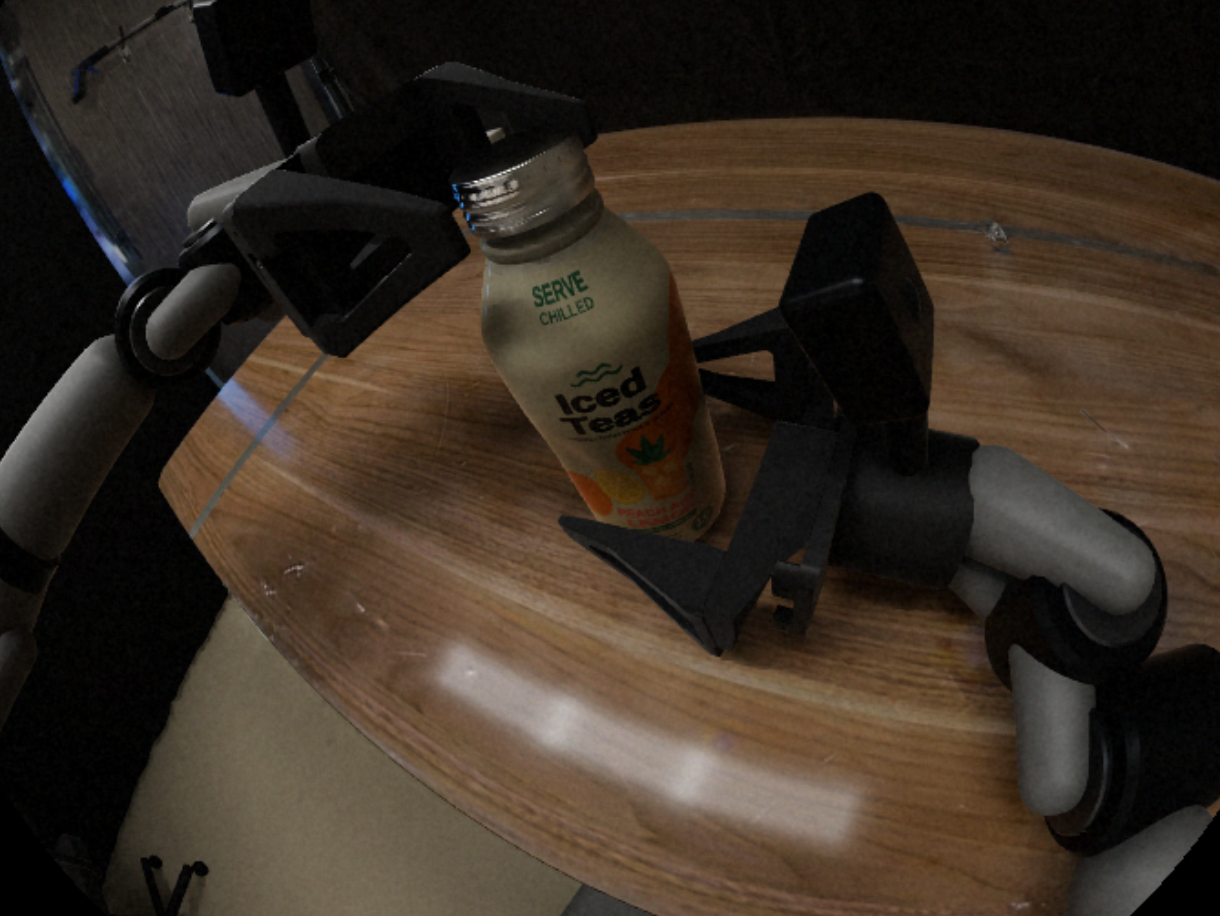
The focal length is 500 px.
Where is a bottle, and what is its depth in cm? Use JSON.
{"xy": [593, 327], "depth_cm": 13.5}
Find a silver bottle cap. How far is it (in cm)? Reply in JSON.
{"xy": [507, 192], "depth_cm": 11.4}
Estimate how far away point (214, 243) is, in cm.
17.9
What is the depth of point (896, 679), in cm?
16.1
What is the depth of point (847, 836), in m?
0.124
